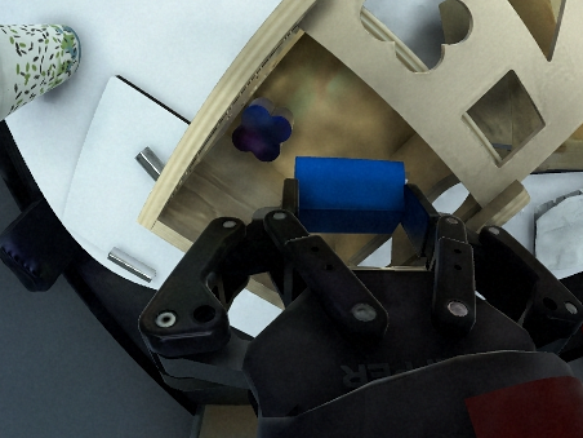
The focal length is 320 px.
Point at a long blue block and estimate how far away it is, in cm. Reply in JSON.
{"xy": [328, 209], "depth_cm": 15.6}
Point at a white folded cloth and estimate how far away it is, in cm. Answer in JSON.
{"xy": [569, 248], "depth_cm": 29.7}
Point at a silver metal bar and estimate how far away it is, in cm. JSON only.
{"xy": [115, 252], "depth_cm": 32.7}
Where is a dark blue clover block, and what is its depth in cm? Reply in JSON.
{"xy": [262, 127], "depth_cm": 21.9}
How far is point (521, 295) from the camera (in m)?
0.107
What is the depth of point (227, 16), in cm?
19.8
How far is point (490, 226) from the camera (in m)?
0.118
